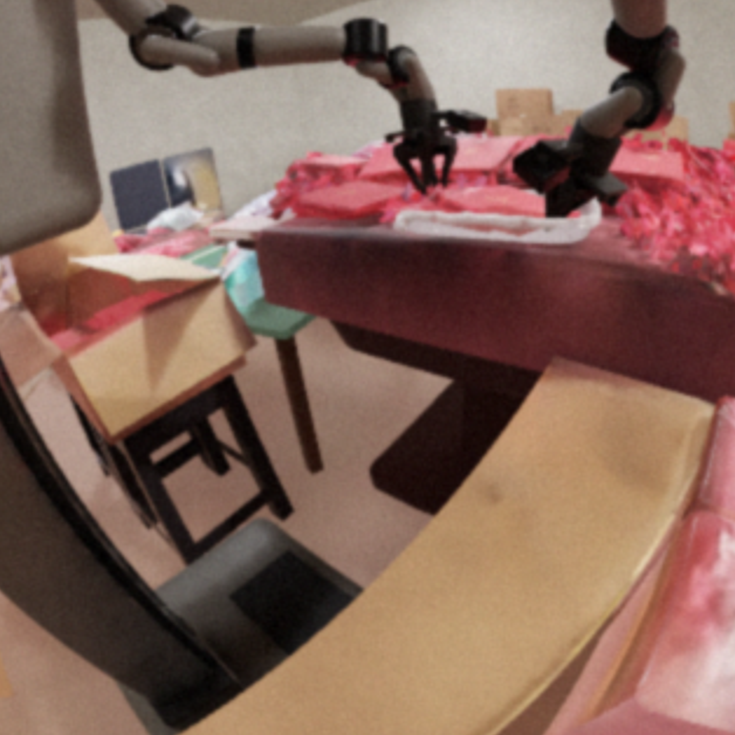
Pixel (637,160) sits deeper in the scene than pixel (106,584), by 7.3 inches.
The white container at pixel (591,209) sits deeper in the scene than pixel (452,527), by 8.6 inches.
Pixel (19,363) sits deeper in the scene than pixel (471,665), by 15.7 inches.
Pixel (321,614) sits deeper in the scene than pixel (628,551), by 15.9 inches.
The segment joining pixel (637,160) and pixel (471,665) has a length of 26.3 inches.
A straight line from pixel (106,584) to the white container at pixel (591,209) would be 28.2 inches long.
